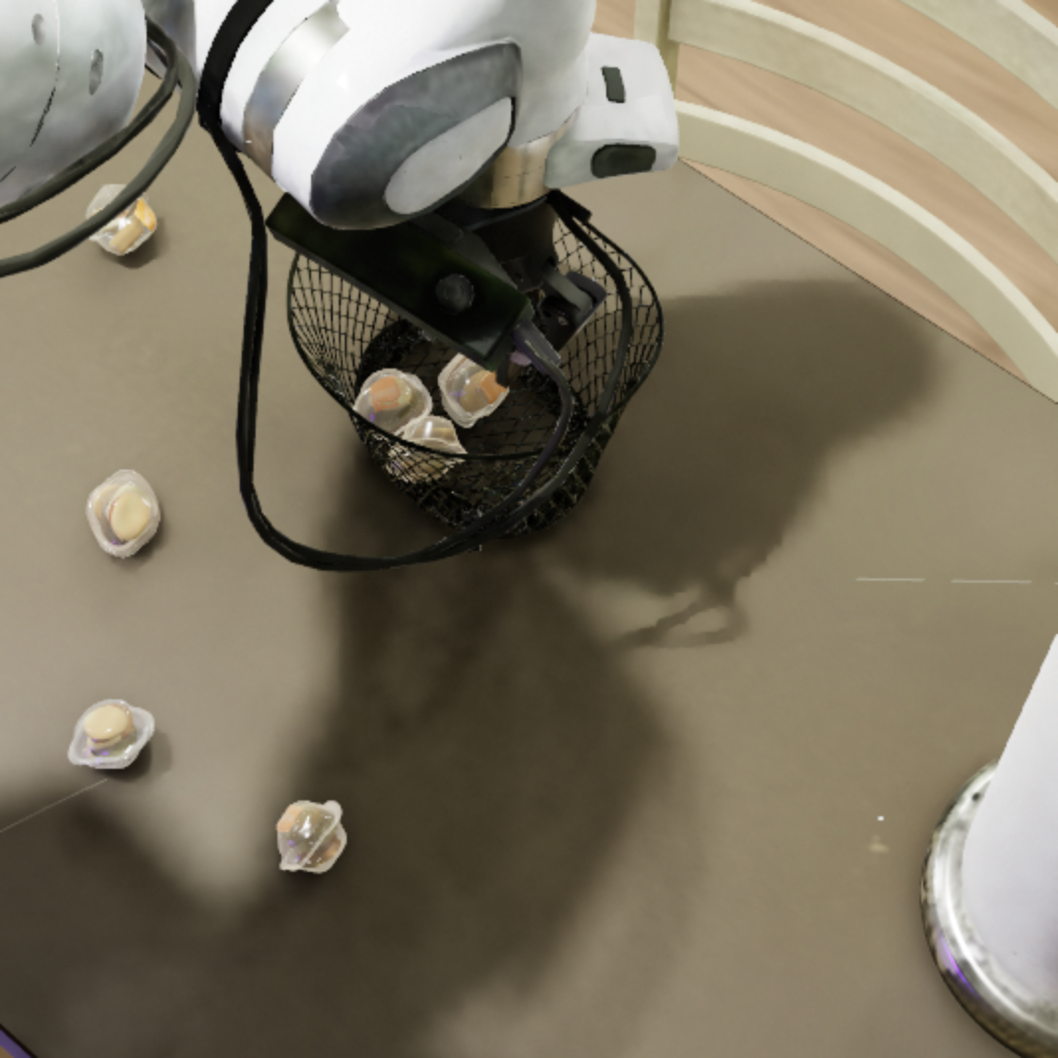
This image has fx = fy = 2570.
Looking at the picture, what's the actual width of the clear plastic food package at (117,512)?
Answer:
0.04 m.
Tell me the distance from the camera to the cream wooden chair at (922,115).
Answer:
1.65 m.
